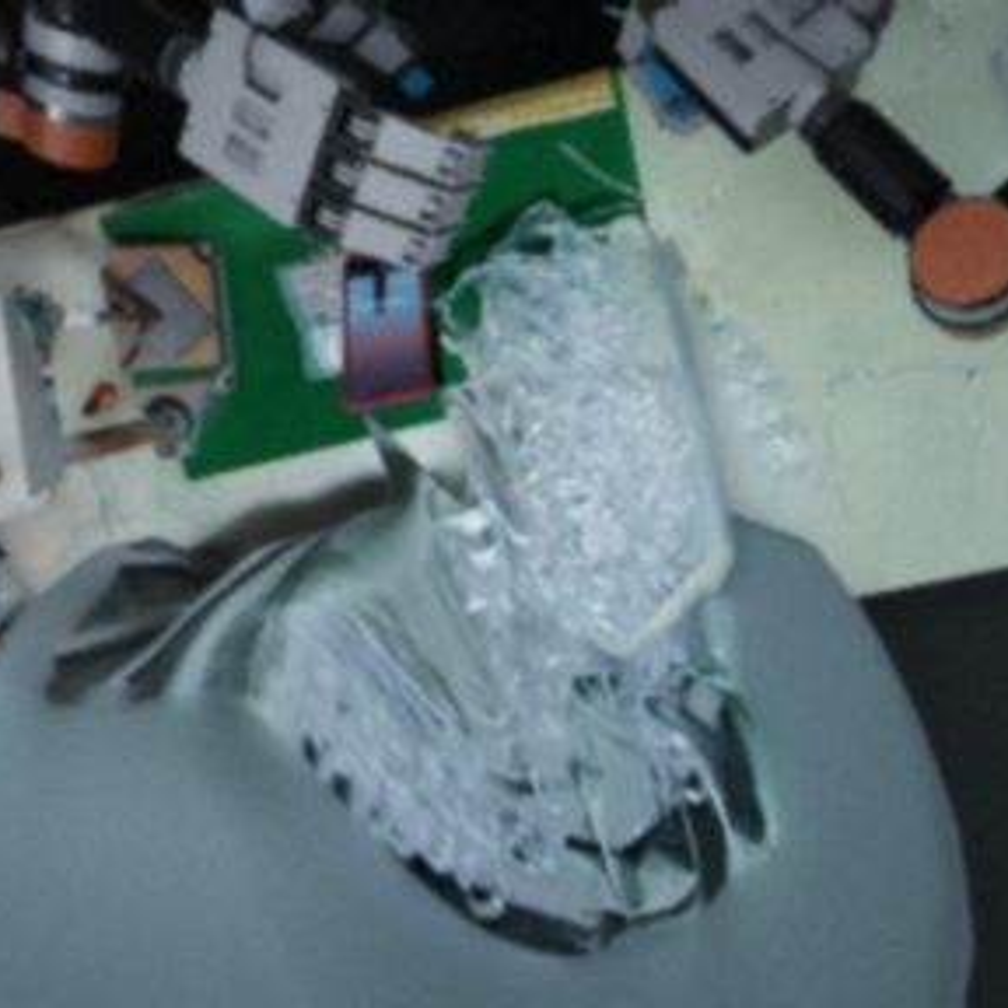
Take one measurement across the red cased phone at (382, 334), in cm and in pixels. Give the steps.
Actual size ≈ 8.0 cm
Opposite edges: (343, 334), (429, 334)
Apparent size = 429 - 343 = 86 px
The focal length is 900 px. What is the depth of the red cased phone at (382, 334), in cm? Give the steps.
Depth = focal length · actual size / apparent size = 900 · 8.0 / 86 = 83.7 cm
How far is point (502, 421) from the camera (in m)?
0.858
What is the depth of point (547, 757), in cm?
94.3
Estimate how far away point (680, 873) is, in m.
0.942
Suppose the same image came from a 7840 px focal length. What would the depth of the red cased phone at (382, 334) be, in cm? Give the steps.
Depth = focal length · actual size / apparent size = 7840 · 8.0 / 86 = 729.3 cm
